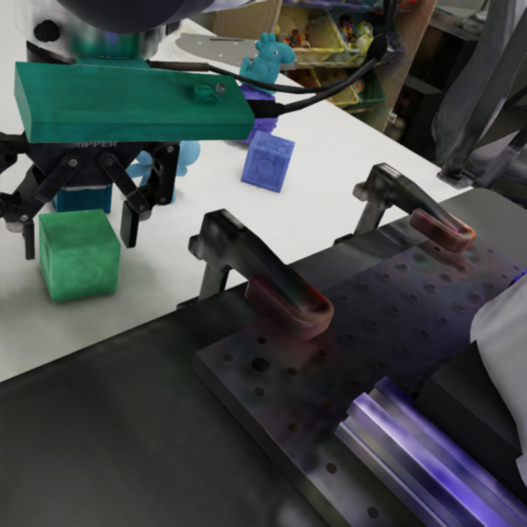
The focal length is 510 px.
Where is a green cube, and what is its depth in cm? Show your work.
Position in the image: (76, 256)
Opposite edges: (76, 210), (83, 296)
Apparent size = √((83 − 76)² + (296 − 210)²) = 86 px
Actual size ≈ 7.5 cm
Distance = focal length × actual size ÷ apparent size = 510 × 7.5 ÷ 86 = 44.5 cm
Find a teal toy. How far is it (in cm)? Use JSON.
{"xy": [254, 71], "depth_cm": 69.5}
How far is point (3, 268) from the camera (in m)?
0.444
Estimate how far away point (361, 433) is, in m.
0.246
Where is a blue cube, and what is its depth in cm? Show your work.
Position in the image: (271, 166)
Opposite edges: (259, 187), (274, 136)
Apparent size = √((274 − 259)² + (187 − 136)²) = 53 px
Actual size ≈ 7.3 cm
Distance = focal length × actual size ÷ apparent size = 510 × 7.3 ÷ 53 = 70.2 cm
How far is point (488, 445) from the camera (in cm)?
22.0
